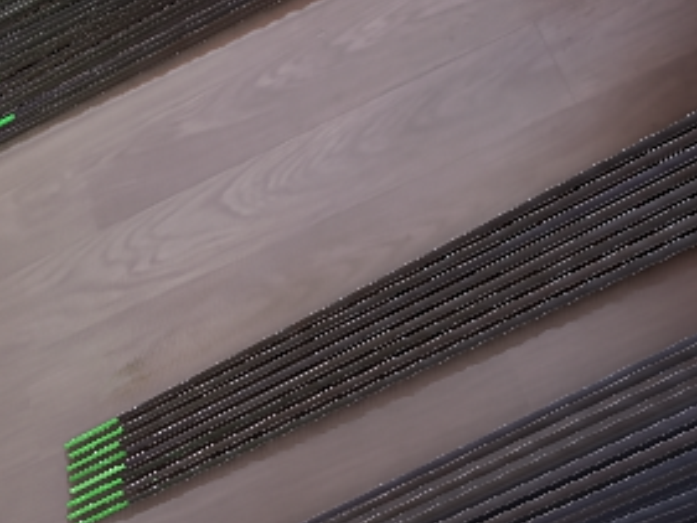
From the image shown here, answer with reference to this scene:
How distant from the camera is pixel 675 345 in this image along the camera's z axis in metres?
1.089

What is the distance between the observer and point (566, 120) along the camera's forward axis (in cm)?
125.1

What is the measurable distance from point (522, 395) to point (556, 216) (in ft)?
0.624

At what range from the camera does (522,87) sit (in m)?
1.285

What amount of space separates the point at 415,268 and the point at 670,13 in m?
0.392

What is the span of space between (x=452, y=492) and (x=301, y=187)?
400mm

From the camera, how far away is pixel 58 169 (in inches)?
58.44

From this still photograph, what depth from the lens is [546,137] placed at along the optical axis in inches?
49.29

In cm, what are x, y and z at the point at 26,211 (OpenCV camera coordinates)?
(-43.2, -6.6, 147.7)

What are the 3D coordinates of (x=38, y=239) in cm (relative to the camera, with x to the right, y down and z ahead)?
(-40.8, -2.9, 145.3)

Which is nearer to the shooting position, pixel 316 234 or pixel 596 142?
pixel 596 142

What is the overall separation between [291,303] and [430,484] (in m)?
0.260

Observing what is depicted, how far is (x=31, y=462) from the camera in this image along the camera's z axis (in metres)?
1.332

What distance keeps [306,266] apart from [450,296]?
176 millimetres

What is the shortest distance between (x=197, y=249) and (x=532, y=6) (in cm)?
48.6

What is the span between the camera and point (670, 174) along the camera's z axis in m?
1.189

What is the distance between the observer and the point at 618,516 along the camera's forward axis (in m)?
1.072

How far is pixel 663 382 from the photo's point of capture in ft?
3.522

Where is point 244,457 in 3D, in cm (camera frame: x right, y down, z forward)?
(-11.4, 21.3, 123.9)
